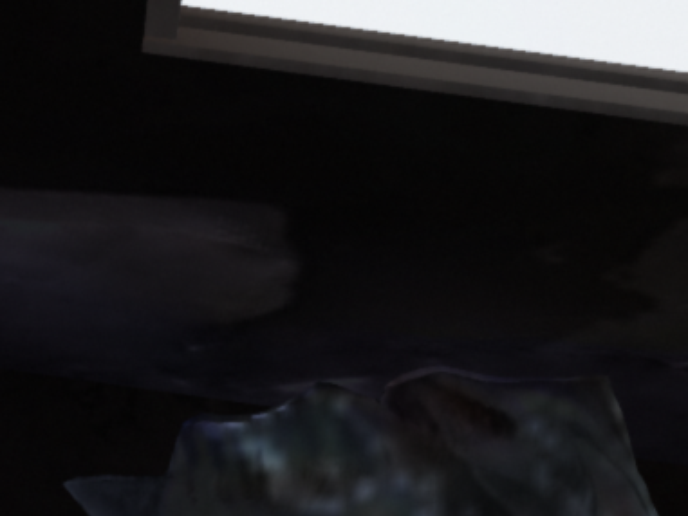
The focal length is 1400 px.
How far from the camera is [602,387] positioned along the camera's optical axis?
597 millimetres

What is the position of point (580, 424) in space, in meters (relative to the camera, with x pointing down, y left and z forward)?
(0.066, -0.093, 0.586)

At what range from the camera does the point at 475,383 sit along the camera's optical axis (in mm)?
582

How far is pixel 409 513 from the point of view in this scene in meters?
0.586

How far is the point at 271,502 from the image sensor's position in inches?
22.02

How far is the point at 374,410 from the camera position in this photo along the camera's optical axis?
0.586 m

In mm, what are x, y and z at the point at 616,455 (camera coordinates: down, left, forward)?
(79, -107, 589)

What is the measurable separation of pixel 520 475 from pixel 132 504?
0.512 ft

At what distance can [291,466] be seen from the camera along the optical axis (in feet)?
1.837

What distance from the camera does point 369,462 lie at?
1.870ft

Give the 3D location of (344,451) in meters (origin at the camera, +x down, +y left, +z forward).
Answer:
(0.077, 0.000, 0.568)

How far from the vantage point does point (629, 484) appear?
58.5 cm

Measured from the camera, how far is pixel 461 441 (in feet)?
1.916
